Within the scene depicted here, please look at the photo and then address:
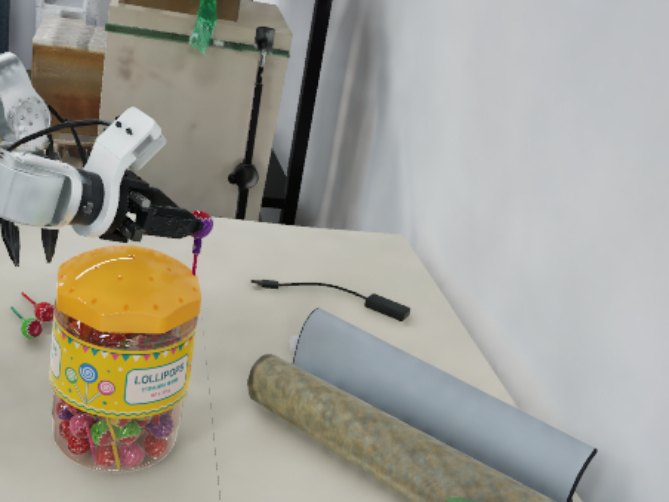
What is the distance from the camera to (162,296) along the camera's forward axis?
0.851m

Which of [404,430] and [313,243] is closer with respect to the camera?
[404,430]

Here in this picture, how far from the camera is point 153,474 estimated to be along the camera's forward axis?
93.0cm

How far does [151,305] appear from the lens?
0.840 m

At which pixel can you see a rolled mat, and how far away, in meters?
(521, 461), 0.969 meters

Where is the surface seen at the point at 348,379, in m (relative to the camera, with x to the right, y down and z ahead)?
(0.016, 0.155, 1.086)

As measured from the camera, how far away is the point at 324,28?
2.264m

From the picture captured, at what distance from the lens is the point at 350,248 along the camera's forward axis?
5.126 feet

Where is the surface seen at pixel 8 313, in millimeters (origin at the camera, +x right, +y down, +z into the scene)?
(-432, 83, 1165)

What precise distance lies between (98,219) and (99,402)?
0.197m

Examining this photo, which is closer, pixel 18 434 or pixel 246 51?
pixel 18 434

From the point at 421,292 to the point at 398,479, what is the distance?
0.526 m

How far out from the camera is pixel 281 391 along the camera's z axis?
1030 millimetres

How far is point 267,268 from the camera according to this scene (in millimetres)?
1428

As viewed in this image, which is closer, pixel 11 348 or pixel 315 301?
pixel 11 348

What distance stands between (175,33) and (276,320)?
0.801 m

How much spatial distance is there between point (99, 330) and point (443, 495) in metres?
0.385

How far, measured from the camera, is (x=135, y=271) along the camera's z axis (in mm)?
859

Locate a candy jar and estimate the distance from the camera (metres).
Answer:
(92, 381), 0.858 metres
